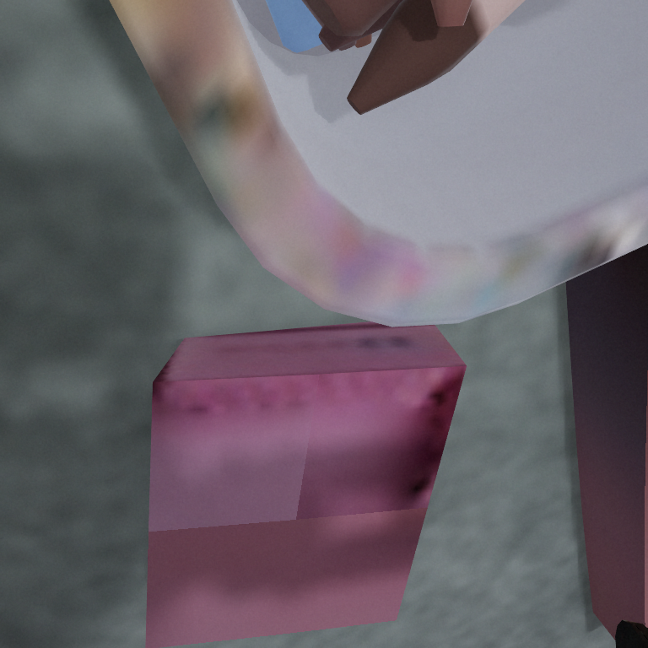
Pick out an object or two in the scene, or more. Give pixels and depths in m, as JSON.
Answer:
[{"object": "pink box", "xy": [318, 515], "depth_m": 0.133}]

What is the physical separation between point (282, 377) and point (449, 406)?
0.119ft

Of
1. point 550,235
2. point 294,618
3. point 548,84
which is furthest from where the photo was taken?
point 294,618

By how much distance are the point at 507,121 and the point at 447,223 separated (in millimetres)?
24

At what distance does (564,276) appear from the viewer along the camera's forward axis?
6.3 cm

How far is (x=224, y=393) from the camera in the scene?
0.12 meters

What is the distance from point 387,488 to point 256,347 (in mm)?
43

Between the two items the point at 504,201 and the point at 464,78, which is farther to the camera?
the point at 464,78

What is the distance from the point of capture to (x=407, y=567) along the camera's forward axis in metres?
0.14

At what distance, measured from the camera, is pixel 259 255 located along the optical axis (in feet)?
0.17

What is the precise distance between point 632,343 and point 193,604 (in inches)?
4.75

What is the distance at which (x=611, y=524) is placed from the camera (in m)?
0.19

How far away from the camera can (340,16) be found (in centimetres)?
6.1

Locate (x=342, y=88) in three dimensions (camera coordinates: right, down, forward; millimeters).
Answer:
(3, -39, 98)

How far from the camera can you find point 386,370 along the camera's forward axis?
0.12 meters

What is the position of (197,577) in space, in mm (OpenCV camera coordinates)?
(-29, 58, 136)

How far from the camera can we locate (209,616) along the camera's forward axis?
14.2 centimetres

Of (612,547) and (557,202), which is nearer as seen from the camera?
(557,202)
